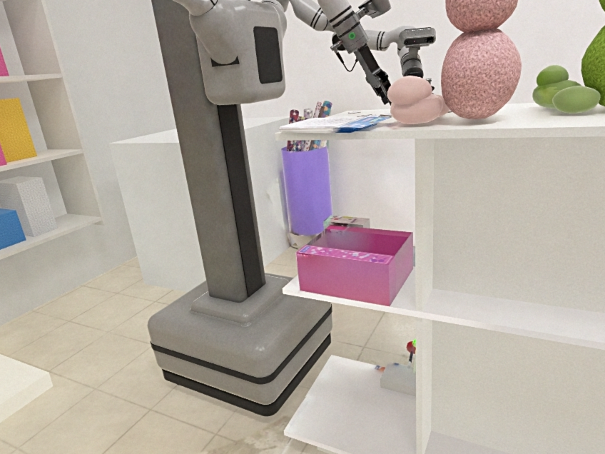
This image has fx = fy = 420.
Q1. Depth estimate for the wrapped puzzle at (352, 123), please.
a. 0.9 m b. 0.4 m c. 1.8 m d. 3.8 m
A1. a

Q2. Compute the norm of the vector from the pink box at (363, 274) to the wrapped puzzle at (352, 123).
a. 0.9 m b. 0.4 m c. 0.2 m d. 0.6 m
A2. b

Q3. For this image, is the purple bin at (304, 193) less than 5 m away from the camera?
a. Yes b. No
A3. a

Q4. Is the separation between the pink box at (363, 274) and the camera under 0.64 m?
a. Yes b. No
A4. b

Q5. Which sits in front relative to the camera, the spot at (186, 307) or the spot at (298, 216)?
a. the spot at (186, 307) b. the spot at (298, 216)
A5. a

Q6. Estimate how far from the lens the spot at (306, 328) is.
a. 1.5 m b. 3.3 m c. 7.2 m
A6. a

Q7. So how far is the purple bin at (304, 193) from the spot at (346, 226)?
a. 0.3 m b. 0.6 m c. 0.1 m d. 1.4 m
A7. d

